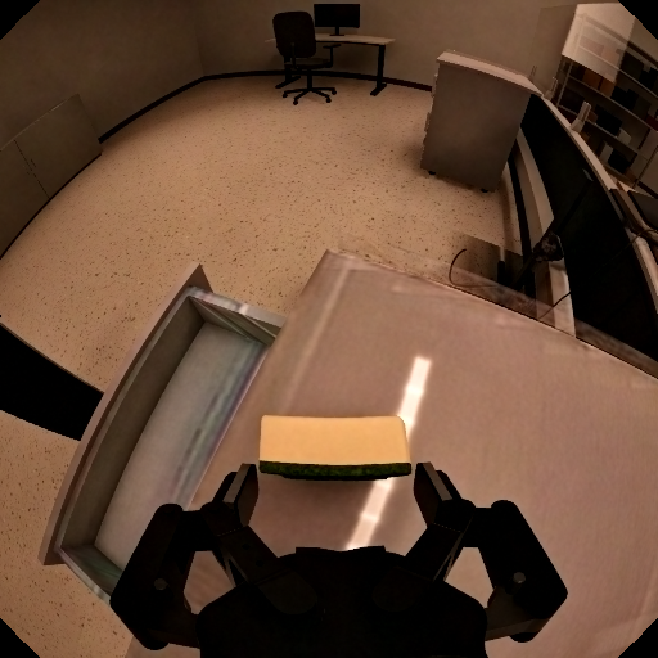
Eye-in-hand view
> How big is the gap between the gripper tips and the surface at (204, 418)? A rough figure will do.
Measured at the fingertips, my distance to the surface at (204, 418) is 37 centimetres.
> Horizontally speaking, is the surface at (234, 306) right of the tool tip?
no
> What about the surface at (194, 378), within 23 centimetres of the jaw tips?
no
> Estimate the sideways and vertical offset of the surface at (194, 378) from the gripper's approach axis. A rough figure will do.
The sideways and vertical offset from the gripper's axis to the surface at (194, 378) is 24 centimetres left and 4 centimetres down.
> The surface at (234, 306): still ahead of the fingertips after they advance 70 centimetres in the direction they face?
no
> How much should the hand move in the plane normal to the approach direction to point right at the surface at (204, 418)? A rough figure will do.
The sideways and vertical offset from the gripper's axis to the surface at (204, 418) is 21 centimetres left and 10 centimetres down.
